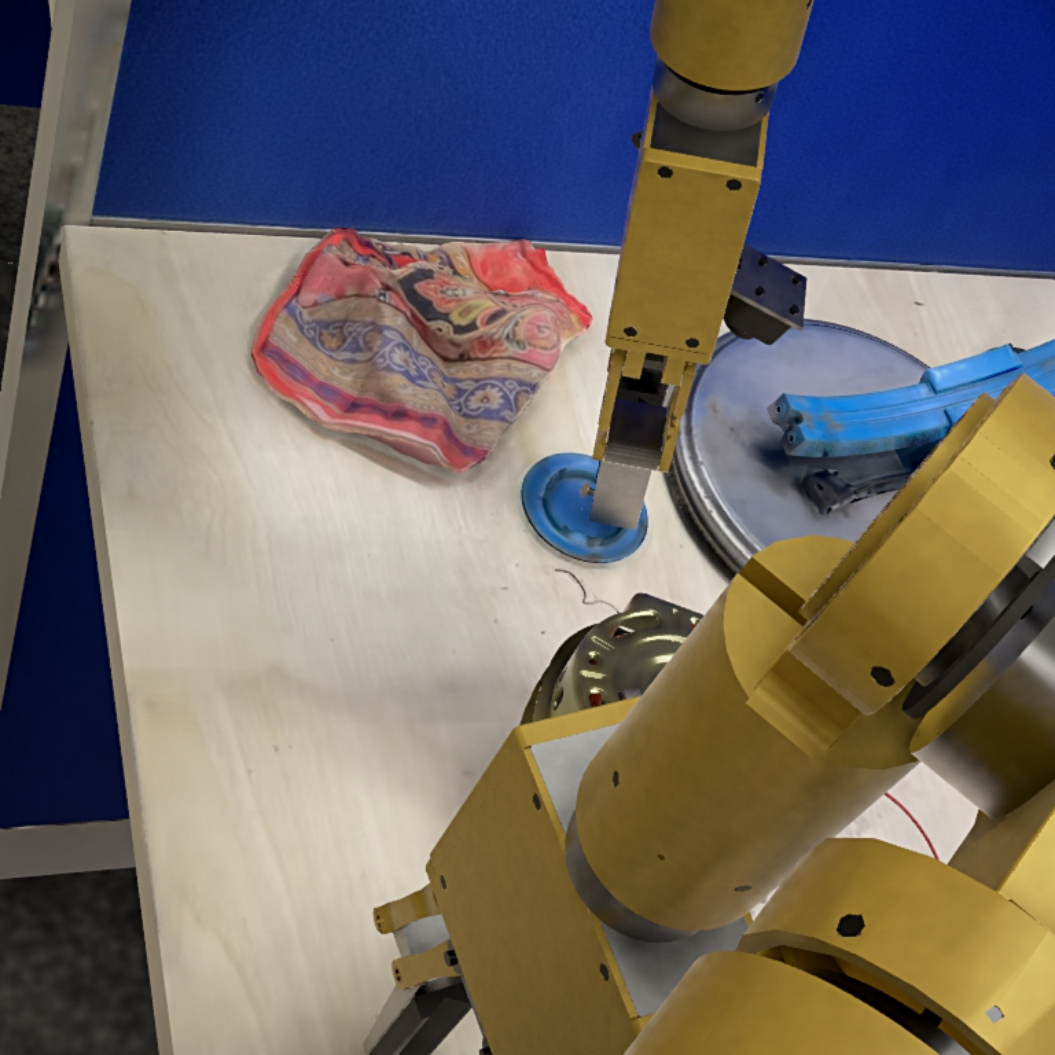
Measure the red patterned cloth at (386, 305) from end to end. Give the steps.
Real size ≈ 12.1 cm
Edge pixels: (309, 251), (527, 405)
Size in pixels = √((527 − 309)² + (405 − 251)²) = 267 px
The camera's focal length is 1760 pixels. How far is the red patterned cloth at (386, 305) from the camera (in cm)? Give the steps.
Distance from the camera = focal length × real size ÷ size in pixels = 1760 × 12.1 ÷ 267 = 79.8 cm
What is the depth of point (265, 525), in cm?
74.6
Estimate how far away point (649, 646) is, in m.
0.645
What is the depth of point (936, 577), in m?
0.275
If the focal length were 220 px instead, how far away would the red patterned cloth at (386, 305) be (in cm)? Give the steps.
Distance from the camera = focal length × real size ÷ size in pixels = 220 × 12.1 ÷ 267 = 10.0 cm
